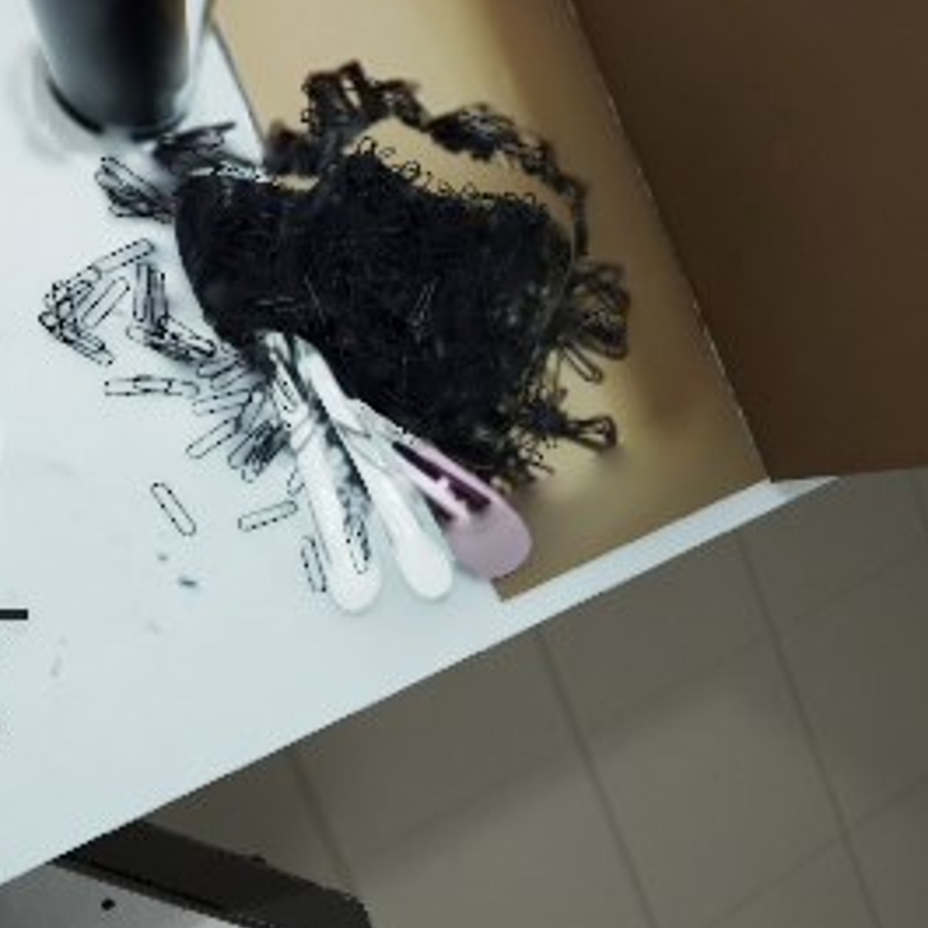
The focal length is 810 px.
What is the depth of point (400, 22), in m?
0.432
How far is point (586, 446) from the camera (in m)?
0.465
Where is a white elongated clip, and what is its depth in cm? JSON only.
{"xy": [407, 544], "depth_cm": 42.1}
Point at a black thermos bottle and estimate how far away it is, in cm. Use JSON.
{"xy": [134, 26], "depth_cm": 31.4}
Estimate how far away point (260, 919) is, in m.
0.740
